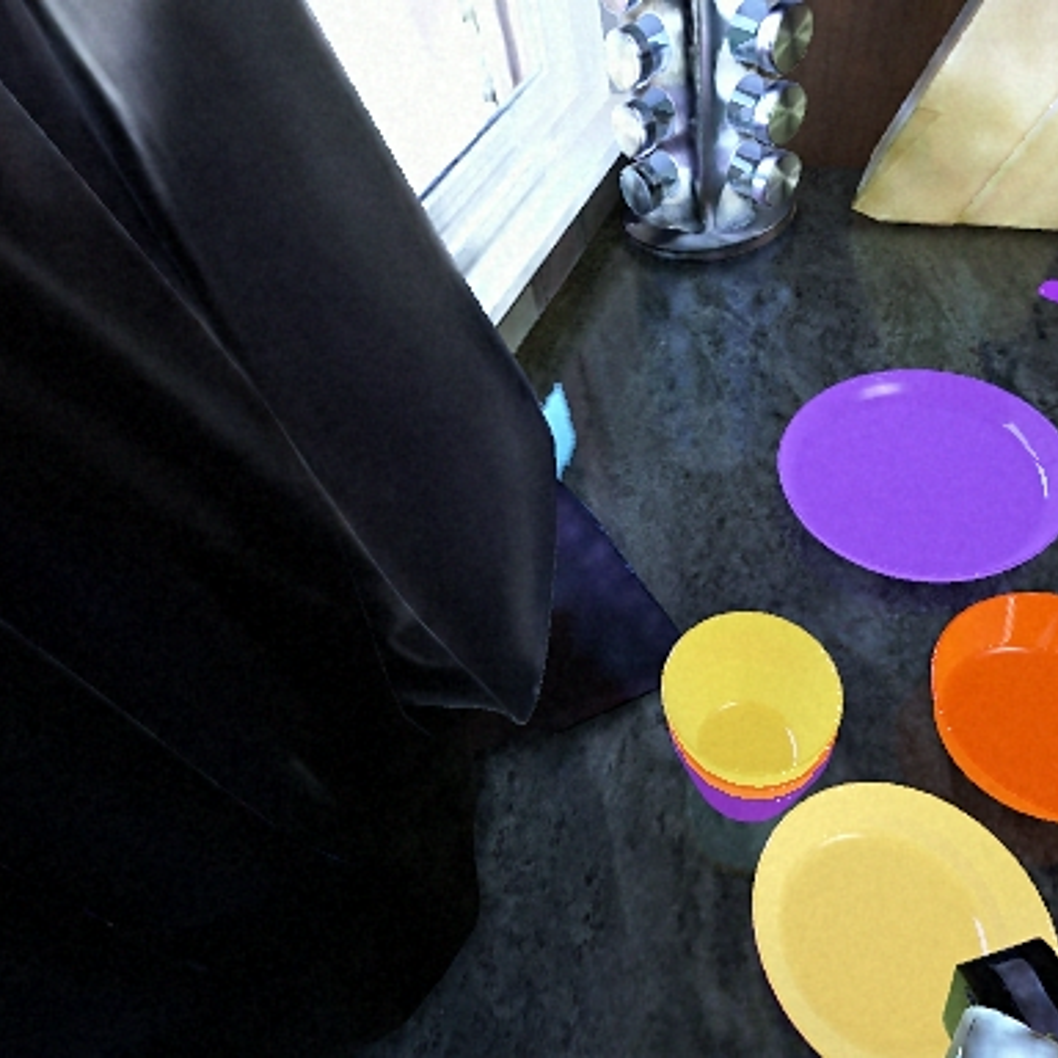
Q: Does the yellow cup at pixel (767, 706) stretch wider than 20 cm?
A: No.
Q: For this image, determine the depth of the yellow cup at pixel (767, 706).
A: Approx. 36.9 cm.
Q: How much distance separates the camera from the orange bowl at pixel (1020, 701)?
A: Approx. 37.9 cm.
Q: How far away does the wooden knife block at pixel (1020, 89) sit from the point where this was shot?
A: Approx. 52.9 cm.
